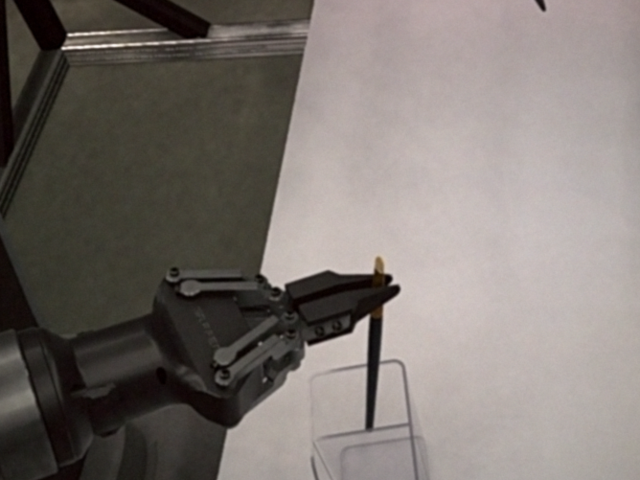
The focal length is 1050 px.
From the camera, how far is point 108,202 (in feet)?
6.241

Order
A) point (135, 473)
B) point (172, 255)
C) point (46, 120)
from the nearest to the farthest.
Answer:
point (135, 473), point (172, 255), point (46, 120)

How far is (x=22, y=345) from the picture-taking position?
50.2 centimetres

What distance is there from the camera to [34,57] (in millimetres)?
2217

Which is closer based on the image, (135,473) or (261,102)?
(135,473)

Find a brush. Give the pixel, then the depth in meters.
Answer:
(371, 372), 0.619 meters

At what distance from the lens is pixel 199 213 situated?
6.030ft

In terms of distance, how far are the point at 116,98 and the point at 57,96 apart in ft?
0.430

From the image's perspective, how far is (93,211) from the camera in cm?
189.7

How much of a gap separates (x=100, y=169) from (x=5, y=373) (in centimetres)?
151.0

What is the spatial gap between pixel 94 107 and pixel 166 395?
1631mm

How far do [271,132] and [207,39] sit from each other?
26.5 centimetres

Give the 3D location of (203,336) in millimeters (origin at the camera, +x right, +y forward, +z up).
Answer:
(-60, 536, -50)

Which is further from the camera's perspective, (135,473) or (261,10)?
(261,10)

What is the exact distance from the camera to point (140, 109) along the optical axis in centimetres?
204.1

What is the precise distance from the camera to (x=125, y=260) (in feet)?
5.928

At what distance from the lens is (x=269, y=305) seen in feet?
1.863

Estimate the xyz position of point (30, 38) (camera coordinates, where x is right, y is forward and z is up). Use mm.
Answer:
(-625, 2261, 434)
